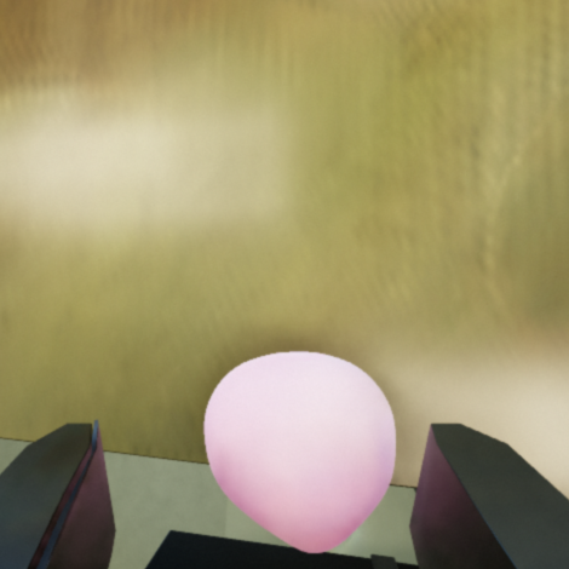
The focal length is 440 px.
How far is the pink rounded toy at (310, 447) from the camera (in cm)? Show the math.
Real size ≈ 3.8 cm
Edge pixels: (225, 376), (377, 503)
Size in pixels = √((377 − 225)² + (503 − 376)²) = 198 px
Depth = focal length × real size ÷ size in pixels = 440 × 3.8 ÷ 198 = 8.4 cm
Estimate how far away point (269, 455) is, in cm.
8.0
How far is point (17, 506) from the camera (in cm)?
5.4
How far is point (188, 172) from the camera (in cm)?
13.4
